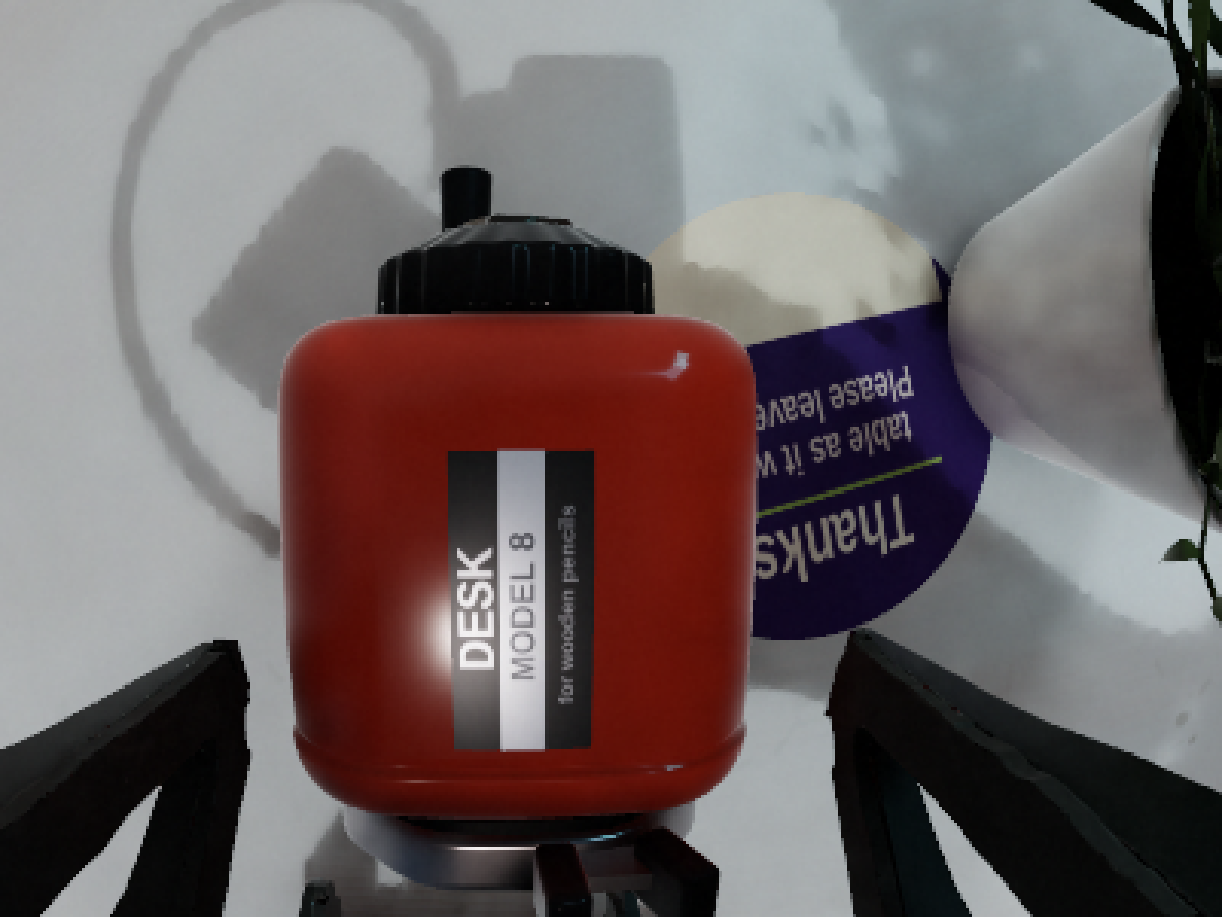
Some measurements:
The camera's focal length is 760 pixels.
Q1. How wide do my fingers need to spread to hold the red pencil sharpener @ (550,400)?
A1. Something like 6 centimetres.

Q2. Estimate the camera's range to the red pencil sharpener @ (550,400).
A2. I'd estimate 8 centimetres.

